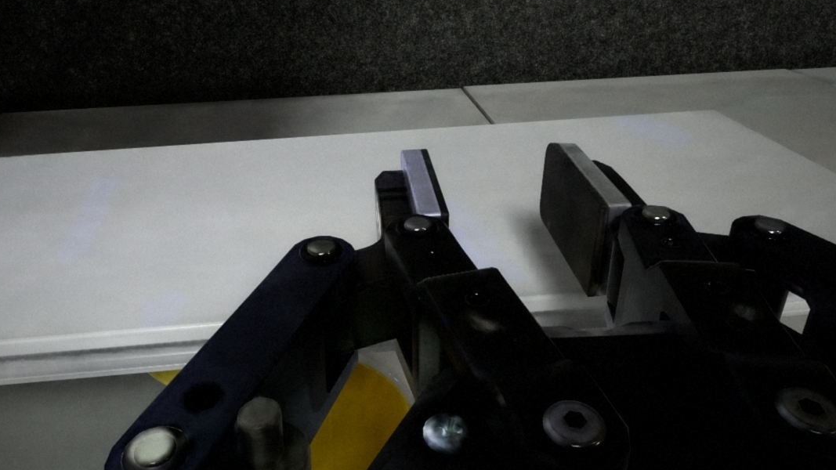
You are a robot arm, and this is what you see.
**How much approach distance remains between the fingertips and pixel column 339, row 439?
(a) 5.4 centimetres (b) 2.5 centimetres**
(a)

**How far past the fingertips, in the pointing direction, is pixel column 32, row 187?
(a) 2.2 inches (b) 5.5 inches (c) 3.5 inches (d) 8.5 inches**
(c)

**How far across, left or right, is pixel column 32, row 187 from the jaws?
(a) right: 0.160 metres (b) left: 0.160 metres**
(b)

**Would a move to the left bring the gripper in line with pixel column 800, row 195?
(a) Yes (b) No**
(b)

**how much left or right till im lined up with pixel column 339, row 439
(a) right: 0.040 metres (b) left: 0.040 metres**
(b)

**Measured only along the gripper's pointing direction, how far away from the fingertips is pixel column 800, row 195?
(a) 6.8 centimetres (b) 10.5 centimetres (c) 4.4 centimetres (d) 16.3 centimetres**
(c)

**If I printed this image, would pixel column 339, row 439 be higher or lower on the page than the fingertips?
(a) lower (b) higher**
(a)

